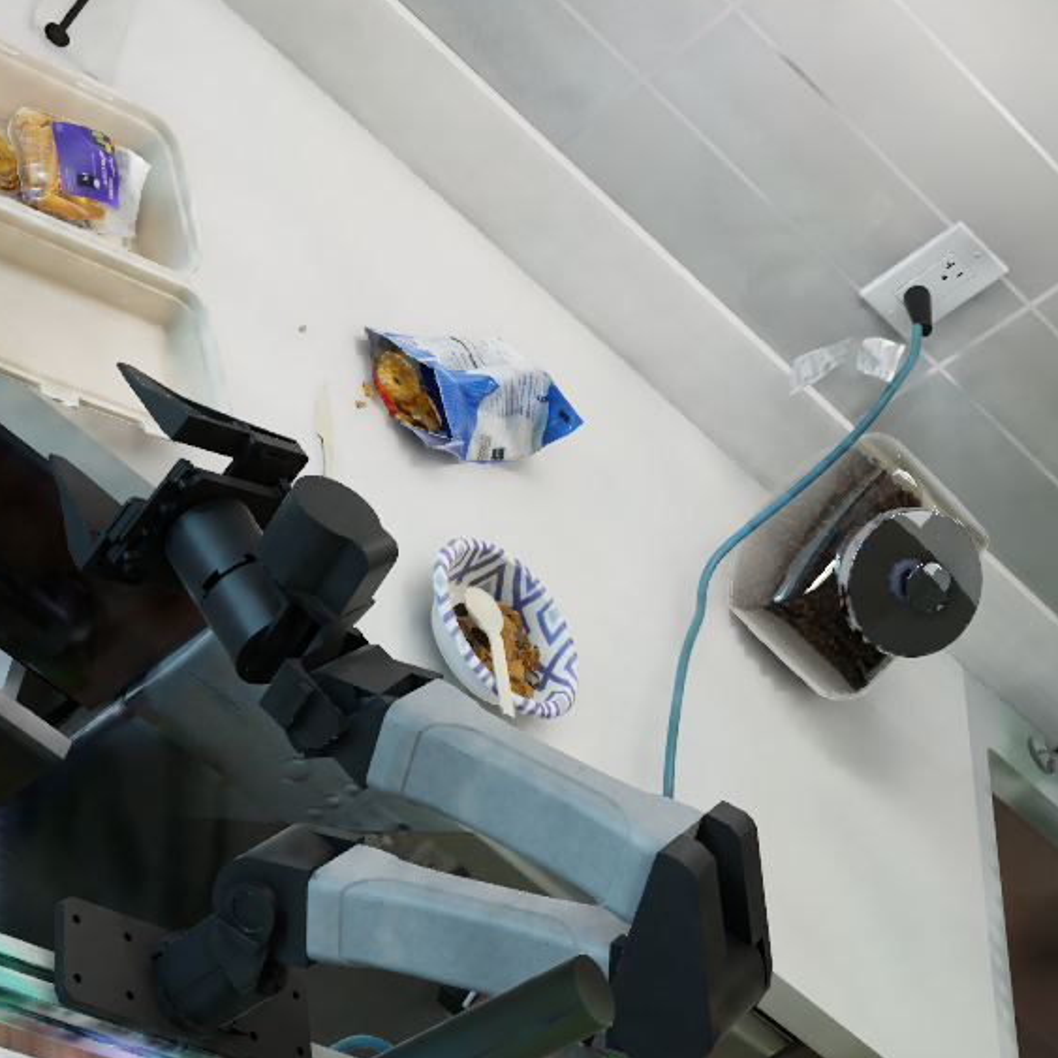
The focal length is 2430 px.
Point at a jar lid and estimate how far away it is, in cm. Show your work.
Pixel: (921, 611)
Opposite edges: (910, 507), (910, 657)
Size in the image = 657 - 507 = 150 px
Physical size ≈ 12.8 cm
Depth = focal length × physical size / size in the image = 2430 × 12.8 / 150 = 207.4 cm
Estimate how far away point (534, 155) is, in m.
2.124
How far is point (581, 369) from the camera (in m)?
2.181
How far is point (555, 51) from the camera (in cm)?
207.6
